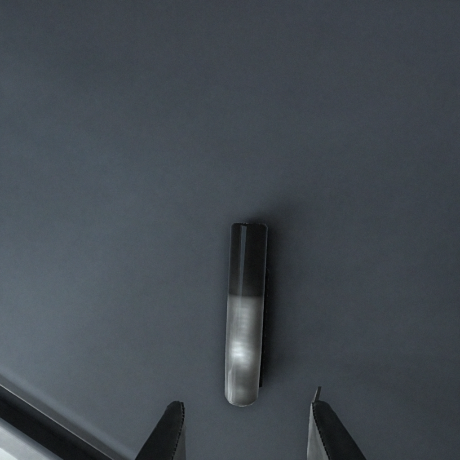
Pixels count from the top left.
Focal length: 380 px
Prompt: Estimate the gripper-frame move that brings the fingertips to pixel 282,29.
Response: Right by 0.4 inches, up by 3.5 inches, forward by 2.9 inches

Prompt: Estimate the gripper-frame move that brings the fingertips to pixel 9,75.
Response: Left by 3.3 inches, up by 3.0 inches, forward by 2.7 inches

Prompt: What is the lateral distance, with direction, from the gripper tips to pixel 239,371?
Response: Left by 0.1 inches

Prompt: how far in front of the tool tip is pixel 239,371, along the approach
Response: 0.7 inches

